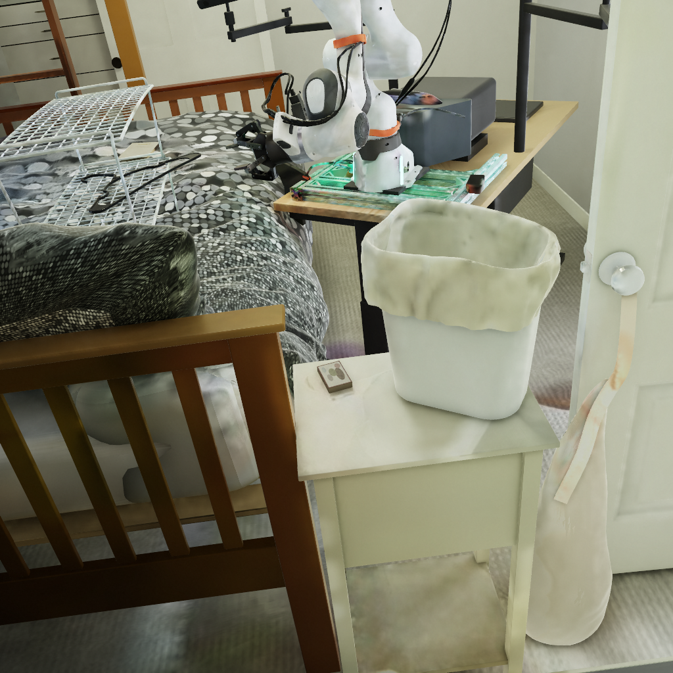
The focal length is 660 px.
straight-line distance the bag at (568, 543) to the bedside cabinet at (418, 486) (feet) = 1.4
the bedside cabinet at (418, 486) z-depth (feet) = 3.4
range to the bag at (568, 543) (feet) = 4.2
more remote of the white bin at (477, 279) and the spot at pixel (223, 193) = spot at pixel (223, 193)
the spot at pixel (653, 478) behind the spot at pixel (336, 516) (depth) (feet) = 1.2
